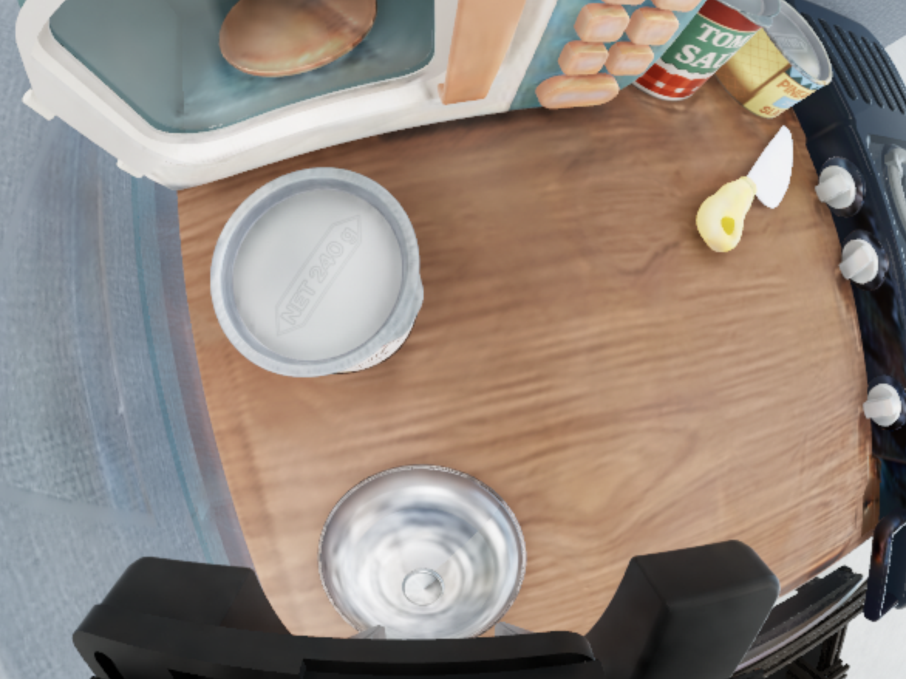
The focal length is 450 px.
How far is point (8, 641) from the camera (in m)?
0.15
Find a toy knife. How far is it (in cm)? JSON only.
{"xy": [718, 234], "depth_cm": 17.1}
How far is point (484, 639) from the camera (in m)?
0.04
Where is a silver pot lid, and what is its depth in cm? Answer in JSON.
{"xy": [467, 579], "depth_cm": 17.8}
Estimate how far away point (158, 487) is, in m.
0.36
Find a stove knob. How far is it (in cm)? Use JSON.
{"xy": [863, 259], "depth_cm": 16.5}
